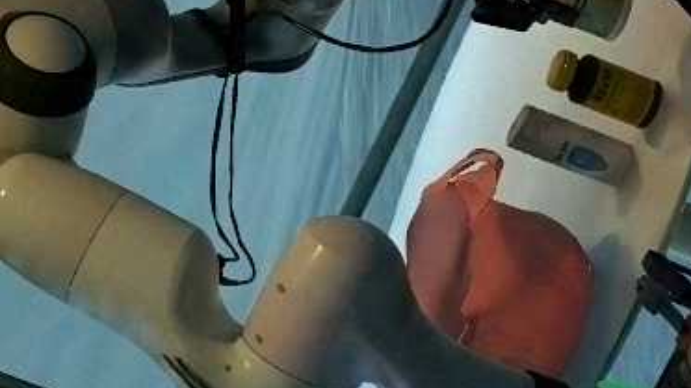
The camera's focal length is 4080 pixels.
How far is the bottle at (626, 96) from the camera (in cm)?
403.6
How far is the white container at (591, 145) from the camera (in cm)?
412.5
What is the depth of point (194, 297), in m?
3.389
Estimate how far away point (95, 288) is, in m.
3.386
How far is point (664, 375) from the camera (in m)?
3.714
